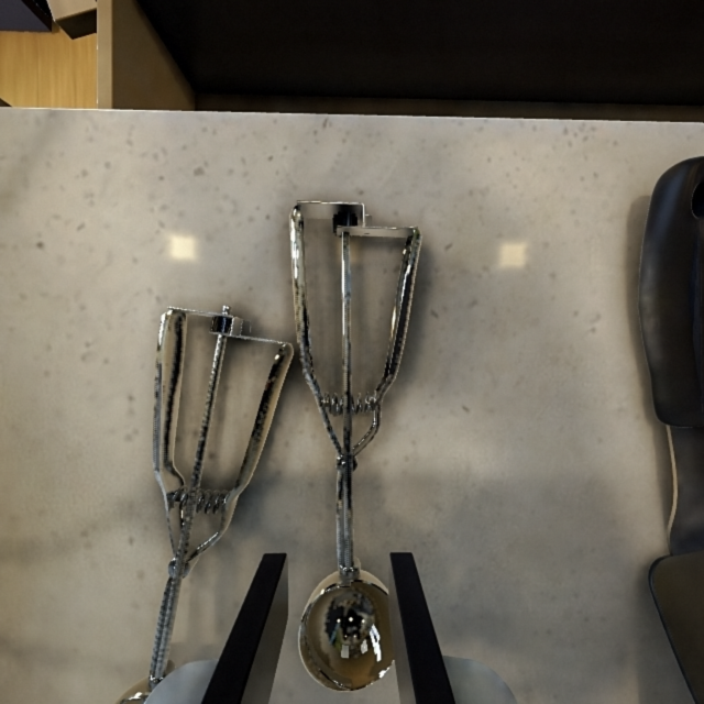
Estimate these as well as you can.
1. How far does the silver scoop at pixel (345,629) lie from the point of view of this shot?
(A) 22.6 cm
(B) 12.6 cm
(B) 12.6 cm
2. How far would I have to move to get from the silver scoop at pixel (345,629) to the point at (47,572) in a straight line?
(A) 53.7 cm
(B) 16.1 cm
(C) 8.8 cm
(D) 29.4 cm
(B) 16.1 cm
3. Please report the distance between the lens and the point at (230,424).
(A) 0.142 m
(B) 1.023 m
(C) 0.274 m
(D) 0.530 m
(A) 0.142 m
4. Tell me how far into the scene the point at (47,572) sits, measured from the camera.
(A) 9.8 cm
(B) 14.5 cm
(B) 14.5 cm
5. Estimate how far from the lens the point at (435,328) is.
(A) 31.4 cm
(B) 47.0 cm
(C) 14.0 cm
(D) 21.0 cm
(C) 14.0 cm
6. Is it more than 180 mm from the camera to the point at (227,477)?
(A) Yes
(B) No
(B) No
